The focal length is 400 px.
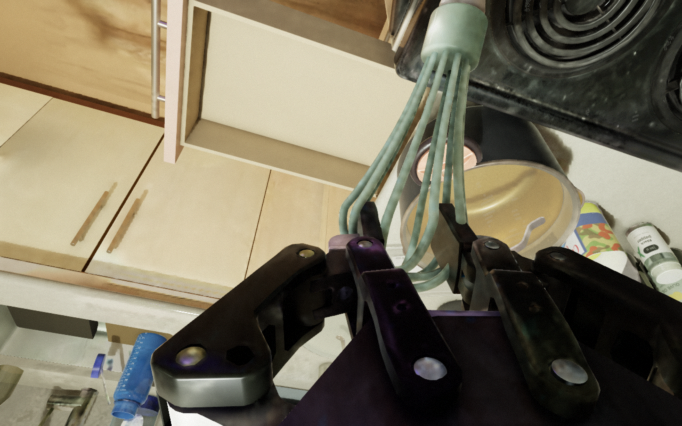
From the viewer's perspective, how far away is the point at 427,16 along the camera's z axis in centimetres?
42.7

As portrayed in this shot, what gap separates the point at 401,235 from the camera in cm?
54.4

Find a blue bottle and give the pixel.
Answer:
(146, 343)

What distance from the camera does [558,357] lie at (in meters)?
0.078

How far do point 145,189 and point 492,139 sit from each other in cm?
111.1

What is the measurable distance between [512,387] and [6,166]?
1473 millimetres

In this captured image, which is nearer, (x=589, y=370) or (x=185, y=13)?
(x=589, y=370)

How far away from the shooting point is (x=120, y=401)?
44.92 inches

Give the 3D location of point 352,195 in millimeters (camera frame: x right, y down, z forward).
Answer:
(5, -8, 169)

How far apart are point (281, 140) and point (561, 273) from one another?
0.694 metres

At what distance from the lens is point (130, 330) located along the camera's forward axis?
1269 mm

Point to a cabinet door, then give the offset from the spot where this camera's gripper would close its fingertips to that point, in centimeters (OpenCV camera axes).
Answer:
[82, 194], offset (-78.0, -5.8, 99.8)

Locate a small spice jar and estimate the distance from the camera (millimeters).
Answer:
(640, 236), 692 millimeters

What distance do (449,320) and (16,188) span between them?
1.383m

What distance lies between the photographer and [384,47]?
0.624m

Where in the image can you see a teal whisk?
(445, 37)

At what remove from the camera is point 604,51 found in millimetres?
447

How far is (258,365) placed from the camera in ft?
0.259

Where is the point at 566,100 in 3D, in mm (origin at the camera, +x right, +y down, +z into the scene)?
(281, -140, 500)

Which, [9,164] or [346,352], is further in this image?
[9,164]

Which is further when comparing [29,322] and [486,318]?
[29,322]
